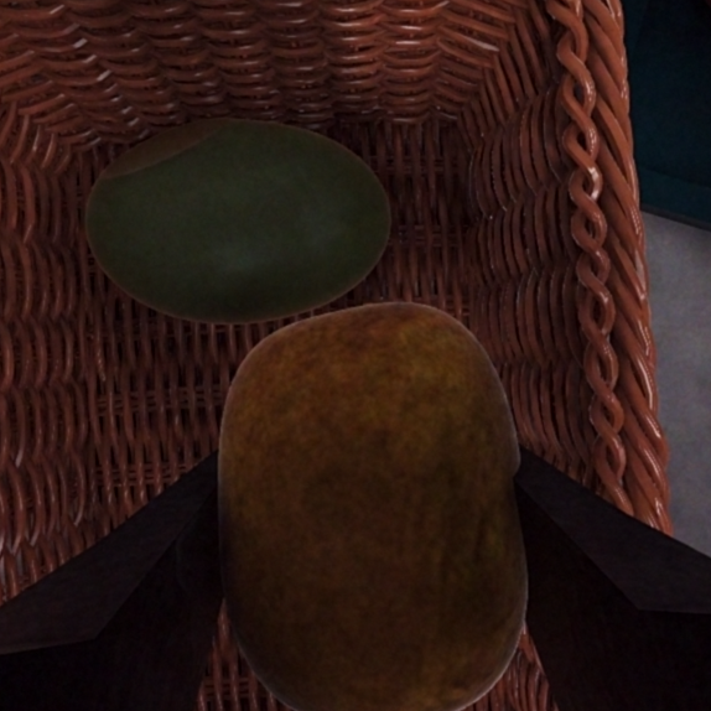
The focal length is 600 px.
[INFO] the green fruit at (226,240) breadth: 5.4 cm
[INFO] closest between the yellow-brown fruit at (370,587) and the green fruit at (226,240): the yellow-brown fruit
